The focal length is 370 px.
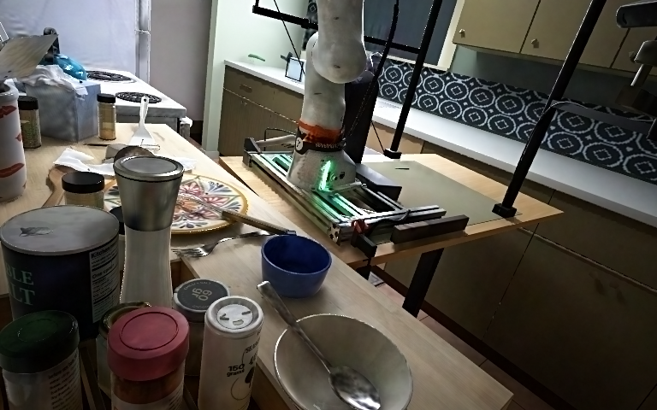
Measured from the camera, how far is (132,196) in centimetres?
34.5

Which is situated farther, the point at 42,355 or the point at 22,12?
the point at 22,12

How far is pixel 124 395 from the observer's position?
0.869 feet

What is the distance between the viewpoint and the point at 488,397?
44.1 centimetres

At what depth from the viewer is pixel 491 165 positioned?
1692 mm

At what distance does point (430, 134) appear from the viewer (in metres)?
1.912

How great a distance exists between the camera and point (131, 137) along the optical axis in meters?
1.014

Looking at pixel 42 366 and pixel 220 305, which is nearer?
pixel 42 366

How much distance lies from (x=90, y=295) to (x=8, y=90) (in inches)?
19.41

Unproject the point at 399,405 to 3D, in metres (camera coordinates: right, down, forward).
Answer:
(0.068, 0.192, 0.352)

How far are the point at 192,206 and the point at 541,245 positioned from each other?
1.485 metres

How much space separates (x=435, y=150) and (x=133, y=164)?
5.717ft

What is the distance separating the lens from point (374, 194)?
104.1cm

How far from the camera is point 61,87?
0.841 metres

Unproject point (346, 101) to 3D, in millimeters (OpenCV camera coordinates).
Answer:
(54, -303, 1072)

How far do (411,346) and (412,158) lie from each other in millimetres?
1256

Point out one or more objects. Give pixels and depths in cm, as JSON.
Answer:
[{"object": "blue container", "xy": [297, 269], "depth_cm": 59.8}, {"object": "spoon", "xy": [358, 386], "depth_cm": 39.1}]

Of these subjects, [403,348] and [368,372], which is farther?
[403,348]
